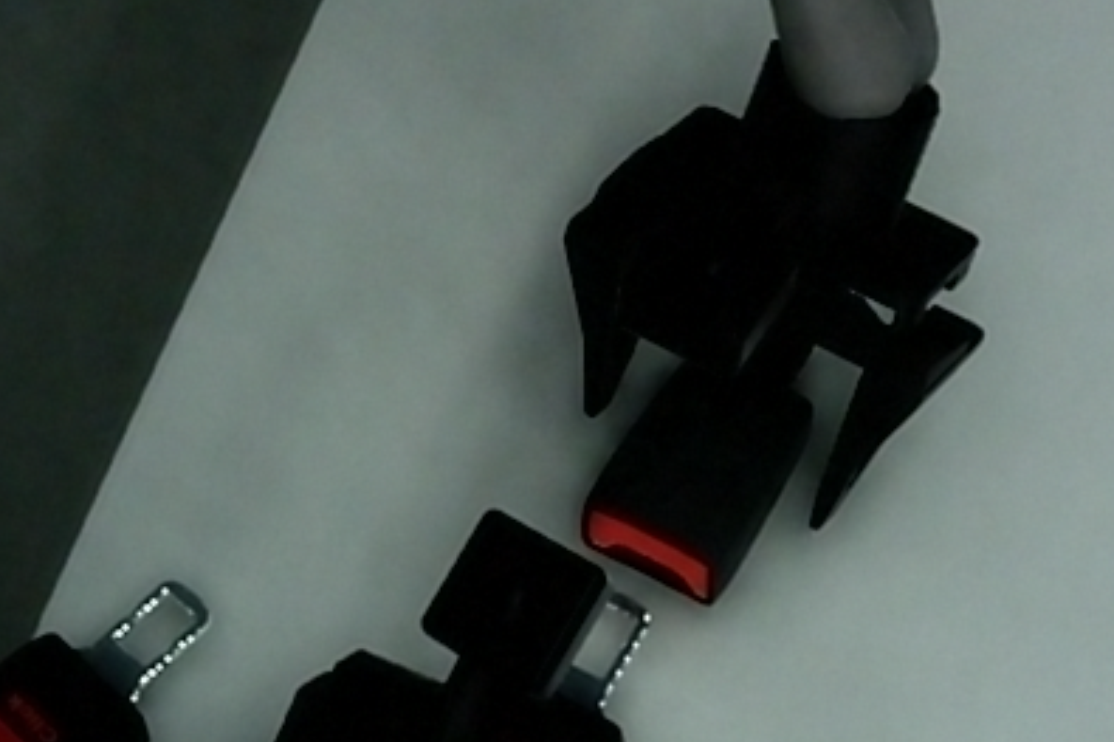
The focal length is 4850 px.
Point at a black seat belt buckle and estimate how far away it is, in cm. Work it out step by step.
Pixel: (714, 441)
Endpoints: (643, 413), (782, 490)
Apparent size = √((782 − 643)² + (490 − 413)²) = 159 px
True size ≈ 5.1 cm
Depth = focal length × true size / apparent size = 4850 × 5.1 / 159 = 155.6 cm
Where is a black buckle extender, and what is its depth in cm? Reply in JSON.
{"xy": [4, 720], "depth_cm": 152.5}
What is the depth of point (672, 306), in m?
1.436
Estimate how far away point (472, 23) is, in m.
1.660
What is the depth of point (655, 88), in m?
1.648
